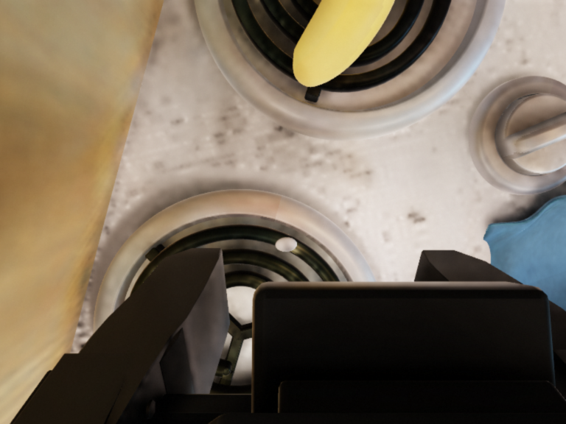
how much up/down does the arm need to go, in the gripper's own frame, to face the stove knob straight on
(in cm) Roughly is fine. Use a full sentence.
From the hand camera's perspective, the stove knob is offset from the gripper centerline by 3cm up.
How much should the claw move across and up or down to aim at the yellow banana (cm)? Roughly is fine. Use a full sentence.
To line the gripper up with the yellow banana, it should move 1cm right and 6cm up.
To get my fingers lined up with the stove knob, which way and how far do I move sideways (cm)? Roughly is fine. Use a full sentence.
Measured left/right from the fingertips, the stove knob sits 10cm right.
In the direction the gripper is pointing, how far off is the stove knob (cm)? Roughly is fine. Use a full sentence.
Depth-wise, along the approach, the stove knob lies in front of the fingers by 8cm.
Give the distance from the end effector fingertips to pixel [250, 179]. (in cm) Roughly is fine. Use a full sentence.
The gap between the jaw tips and pixel [250, 179] is about 8cm.
